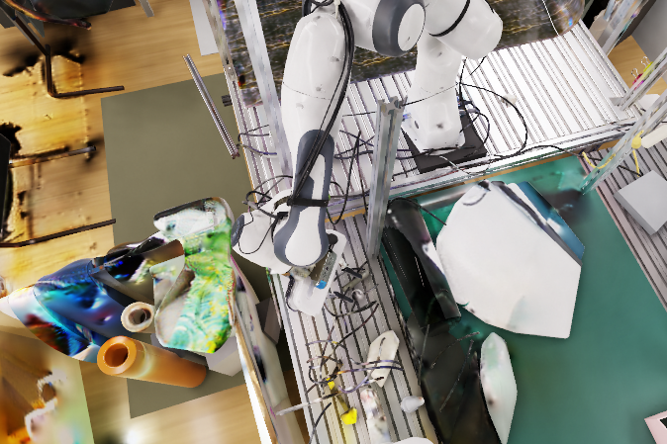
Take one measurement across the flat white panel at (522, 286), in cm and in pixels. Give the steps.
Physical size: about 41.7 cm
Opposite edges: (447, 218), (569, 329)
Size in the image = sqrt((569 - 447)^2 + (329 - 218)^2) = 165 px
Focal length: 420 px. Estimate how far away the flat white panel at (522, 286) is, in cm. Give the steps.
Depth = focal length * physical size / size in the image = 420 * 41.7 / 165 = 106.1 cm
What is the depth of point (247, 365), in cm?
117.1
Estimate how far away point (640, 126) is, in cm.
93.8
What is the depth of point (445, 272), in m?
1.091
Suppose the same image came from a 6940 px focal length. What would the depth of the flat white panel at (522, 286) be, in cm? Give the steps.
Depth = focal length * physical size / size in the image = 6940 * 41.7 / 165 = 1753.9 cm
